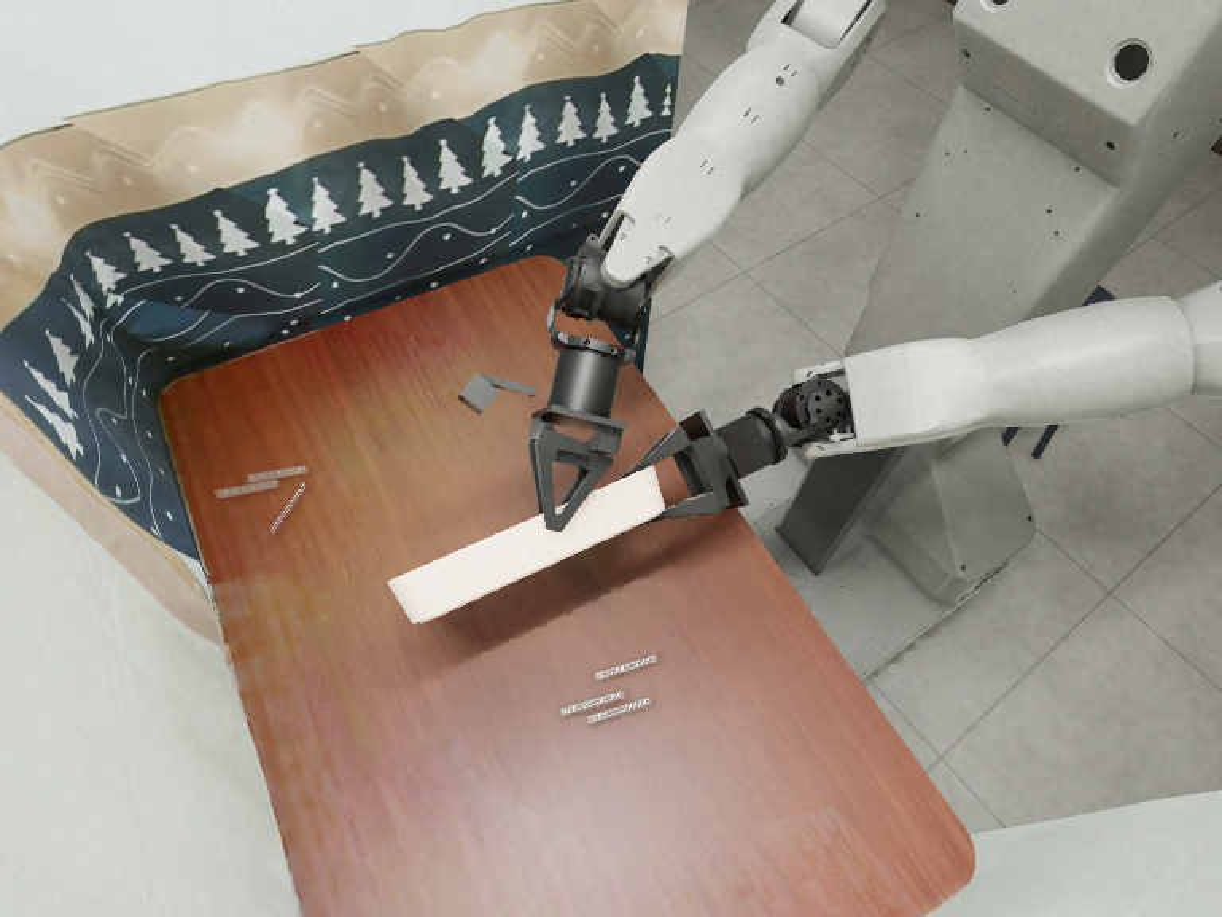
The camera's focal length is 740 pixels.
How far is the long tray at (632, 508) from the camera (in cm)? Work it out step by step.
True size ≈ 24.5 cm
Edges: (401, 604), (660, 490)
Size in pixels = √((660 − 401)² + (604 − 490)²) = 283 px
Depth = focal length × true size / size in pixels = 740 × 24.5 / 283 = 64.1 cm
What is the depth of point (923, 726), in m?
1.513
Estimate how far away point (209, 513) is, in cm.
89.2
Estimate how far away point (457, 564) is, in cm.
62.2
